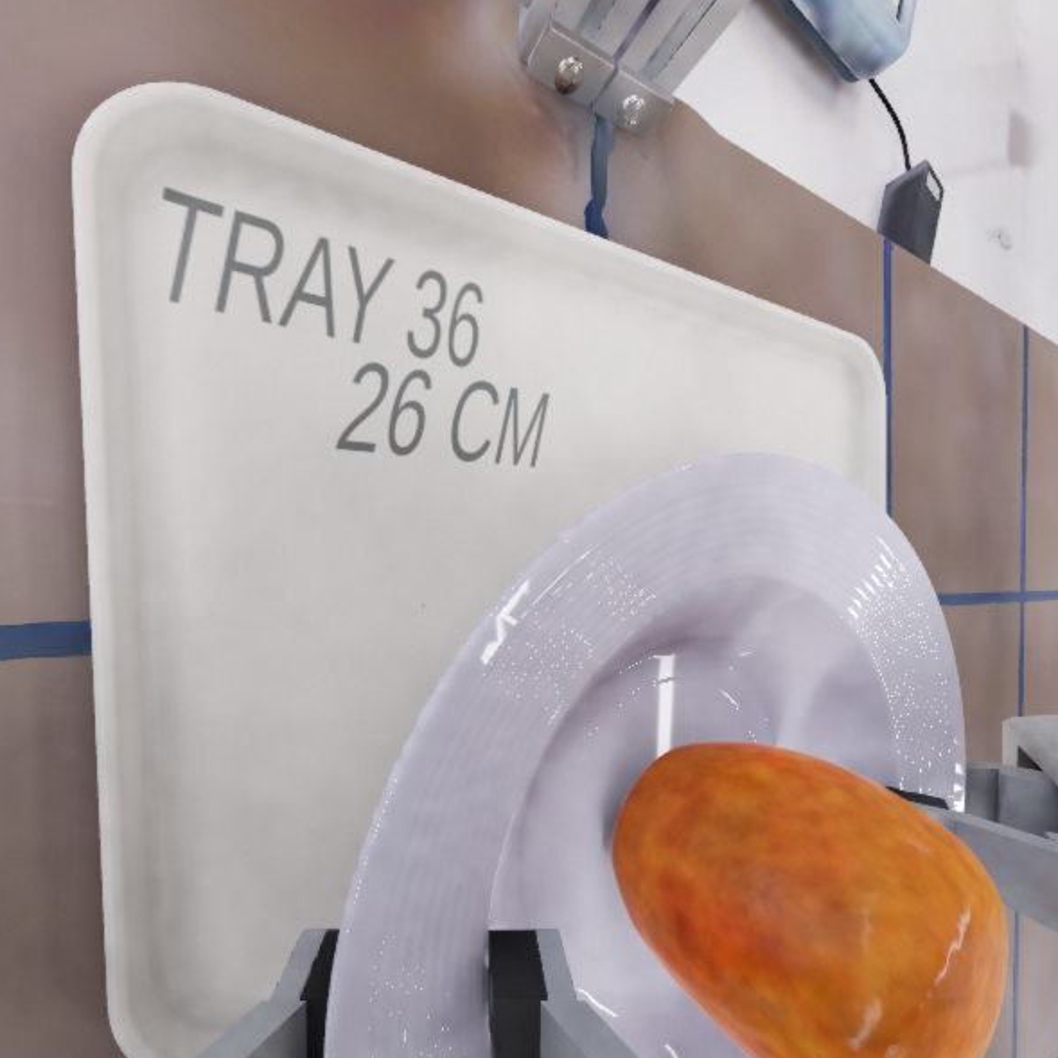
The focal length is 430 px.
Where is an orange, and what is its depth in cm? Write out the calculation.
Pixel: (766, 902)
Edges: (725, 1034), (903, 797)
Span in pixels = sqrt((903 - 725)**2 + (1034 - 797)**2) = 296 px
Physical span ~ 6.2 cm
Depth = focal length * physical span / span in pixels = 430 * 6.2 / 296 = 9.0 cm
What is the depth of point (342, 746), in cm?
14.4
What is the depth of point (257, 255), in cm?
13.2
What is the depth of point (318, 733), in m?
0.14
